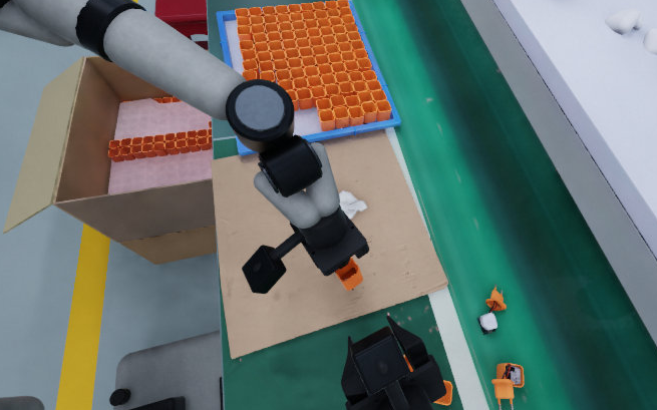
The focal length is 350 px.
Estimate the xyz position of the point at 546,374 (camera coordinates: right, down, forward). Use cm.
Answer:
(38.0, 29.0, 56.2)

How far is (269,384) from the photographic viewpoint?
1.920 ft

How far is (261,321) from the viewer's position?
621mm

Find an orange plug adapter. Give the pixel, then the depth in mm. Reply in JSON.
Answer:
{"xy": [514, 372], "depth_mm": 540}

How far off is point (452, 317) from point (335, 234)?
1.068 feet

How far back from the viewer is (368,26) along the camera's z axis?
0.942m

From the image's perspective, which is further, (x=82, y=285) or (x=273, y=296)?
(x=82, y=285)

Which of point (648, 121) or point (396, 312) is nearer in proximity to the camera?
point (648, 121)

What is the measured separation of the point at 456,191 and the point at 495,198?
85 millimetres

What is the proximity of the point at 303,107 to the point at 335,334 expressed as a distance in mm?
484

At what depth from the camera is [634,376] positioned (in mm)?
549

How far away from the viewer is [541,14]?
0.281 m

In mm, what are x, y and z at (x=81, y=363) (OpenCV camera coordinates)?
(-786, 512, 1362)

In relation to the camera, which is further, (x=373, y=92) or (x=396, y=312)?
(x=373, y=92)

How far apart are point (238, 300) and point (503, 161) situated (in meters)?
0.619

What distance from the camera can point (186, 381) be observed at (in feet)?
3.722

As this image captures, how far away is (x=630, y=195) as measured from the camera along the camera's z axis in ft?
0.687

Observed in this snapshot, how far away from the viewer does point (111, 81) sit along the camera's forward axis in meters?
1.306
